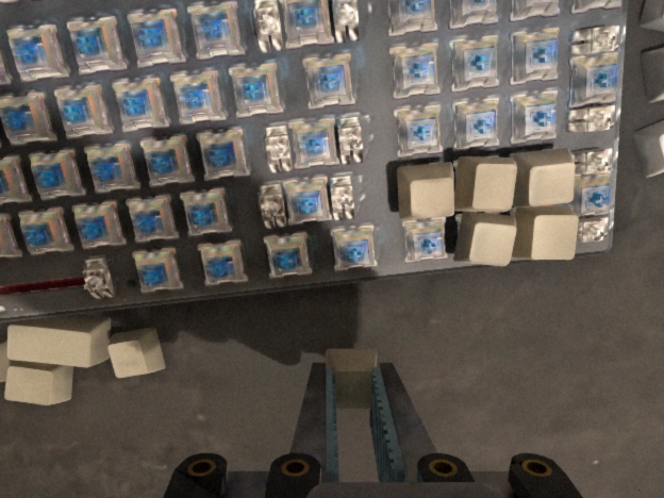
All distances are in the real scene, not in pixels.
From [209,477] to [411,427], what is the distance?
0.06m

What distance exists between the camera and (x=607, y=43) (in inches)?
6.28

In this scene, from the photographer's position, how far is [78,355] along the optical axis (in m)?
0.20

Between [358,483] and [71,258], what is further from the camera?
[71,258]

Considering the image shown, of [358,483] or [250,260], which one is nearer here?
[358,483]

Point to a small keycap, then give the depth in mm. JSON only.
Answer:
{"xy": [498, 184], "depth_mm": 163}

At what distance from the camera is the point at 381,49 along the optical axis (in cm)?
16.7

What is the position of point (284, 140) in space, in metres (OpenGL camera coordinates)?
(-0.016, 0.036, -0.171)

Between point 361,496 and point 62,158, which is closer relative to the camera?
point 361,496

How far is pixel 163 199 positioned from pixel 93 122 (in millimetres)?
33

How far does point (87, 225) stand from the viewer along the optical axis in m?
0.18

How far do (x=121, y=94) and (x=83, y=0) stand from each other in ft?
0.10

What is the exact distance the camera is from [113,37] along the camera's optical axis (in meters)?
0.16

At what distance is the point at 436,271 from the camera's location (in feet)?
0.63

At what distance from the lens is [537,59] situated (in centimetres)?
16.3

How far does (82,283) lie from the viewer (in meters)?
0.19

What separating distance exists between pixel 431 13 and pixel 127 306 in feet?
0.48

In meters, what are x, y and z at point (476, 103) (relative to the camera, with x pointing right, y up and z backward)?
(0.048, 0.048, -0.171)
